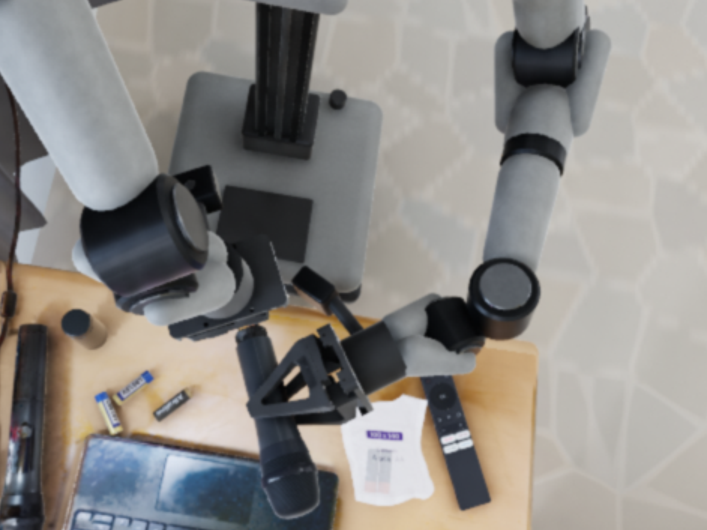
How far off is the black microphone at 294,499 from whoever took this picture? Round it.
59 centimeters.
Find which of the point at 248,179 and the white plastic bag at 376,463 lies farther from the camera.
The point at 248,179.
What's the difference between how far the black remote control at 461,442 is and how far the point at 533,257 is from the camera? Round it.
20 centimeters.
Along the camera's depth axis, how much farther is the point at 565,116 than the point at 42,2? Round it.
36 centimeters.
Tell me the distance from the camera to the point at 353,284. Round it.
154 centimeters.
From the camera's point of view, which is nearer: the point at 140,158 or the point at 77,340?
The point at 140,158.
